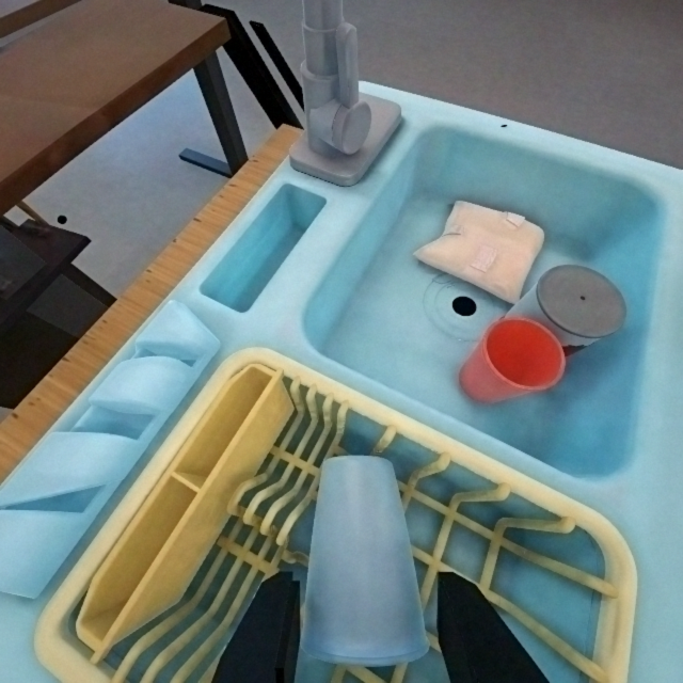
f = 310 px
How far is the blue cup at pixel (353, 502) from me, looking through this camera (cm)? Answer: 13.3
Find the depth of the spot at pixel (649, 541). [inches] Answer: 4.8
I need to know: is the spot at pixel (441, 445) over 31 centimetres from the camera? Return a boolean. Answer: false
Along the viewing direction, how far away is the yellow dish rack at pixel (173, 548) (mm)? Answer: 118
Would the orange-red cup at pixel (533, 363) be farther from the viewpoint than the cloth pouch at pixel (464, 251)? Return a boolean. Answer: false
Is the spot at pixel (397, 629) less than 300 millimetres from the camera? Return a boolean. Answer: true
